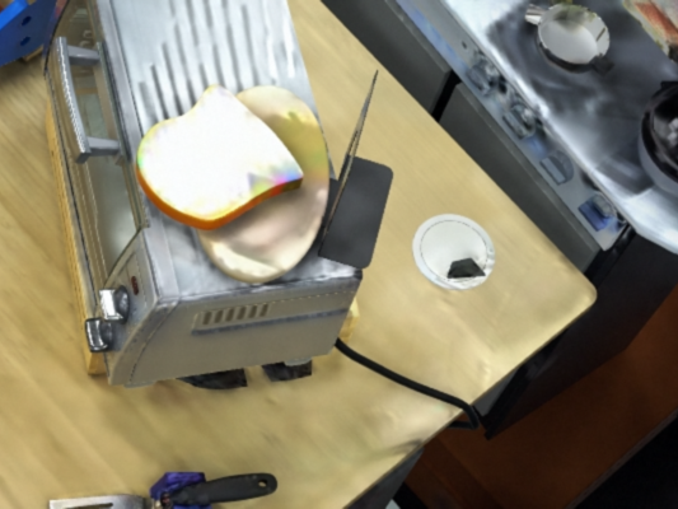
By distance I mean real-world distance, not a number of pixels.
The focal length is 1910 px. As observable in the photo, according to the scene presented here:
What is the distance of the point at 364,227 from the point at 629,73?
0.57 metres

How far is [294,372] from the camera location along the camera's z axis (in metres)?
2.00

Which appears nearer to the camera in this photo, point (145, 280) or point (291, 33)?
point (145, 280)

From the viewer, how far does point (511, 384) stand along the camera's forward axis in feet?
8.59

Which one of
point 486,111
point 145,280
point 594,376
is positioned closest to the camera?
point 145,280

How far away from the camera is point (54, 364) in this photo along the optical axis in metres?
1.96

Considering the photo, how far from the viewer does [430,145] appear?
7.100 ft

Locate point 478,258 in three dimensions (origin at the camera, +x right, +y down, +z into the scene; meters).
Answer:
(0.154, 0.005, 2.106)

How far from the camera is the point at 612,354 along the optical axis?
110.69 inches

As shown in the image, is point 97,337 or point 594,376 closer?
point 97,337

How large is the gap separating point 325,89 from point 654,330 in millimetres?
916

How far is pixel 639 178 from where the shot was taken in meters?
2.17

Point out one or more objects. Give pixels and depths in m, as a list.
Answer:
- toy bread slice (207, 144): 1.769 m
- wooden crate (84, 300): 1.920 m
- spatula (183, 490): 1.872 m
- black stand (364, 202): 1.819 m

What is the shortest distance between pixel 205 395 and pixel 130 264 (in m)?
0.24

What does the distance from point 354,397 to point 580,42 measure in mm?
537

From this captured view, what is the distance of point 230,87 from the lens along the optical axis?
6.088 feet

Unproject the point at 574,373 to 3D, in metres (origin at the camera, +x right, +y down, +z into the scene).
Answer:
(0.336, 0.170, 2.731)

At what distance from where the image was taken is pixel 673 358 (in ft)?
9.41
